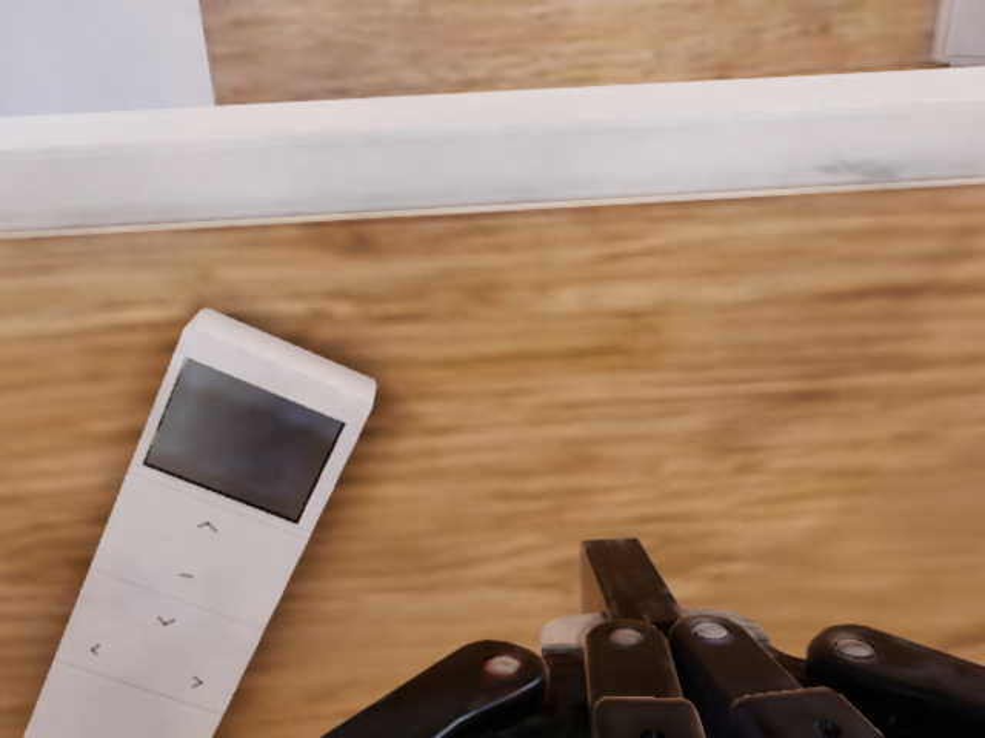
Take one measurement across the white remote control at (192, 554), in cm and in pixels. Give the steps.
Actual size ≈ 4.0 cm
Opposite edges: (109, 519), (281, 593)
Size in the image = sqrt((281 - 109)^2 + (593 - 519)^2) = 187 px
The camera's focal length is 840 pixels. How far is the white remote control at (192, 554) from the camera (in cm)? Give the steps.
Distance = focal length * actual size / size in the image = 840 * 4.0 / 187 = 18.0 cm
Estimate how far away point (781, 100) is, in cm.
20.0
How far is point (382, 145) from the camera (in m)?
0.176
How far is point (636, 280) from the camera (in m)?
0.183
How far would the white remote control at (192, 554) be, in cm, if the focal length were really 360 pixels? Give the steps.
Distance = focal length * actual size / size in the image = 360 * 4.0 / 187 = 7.7 cm
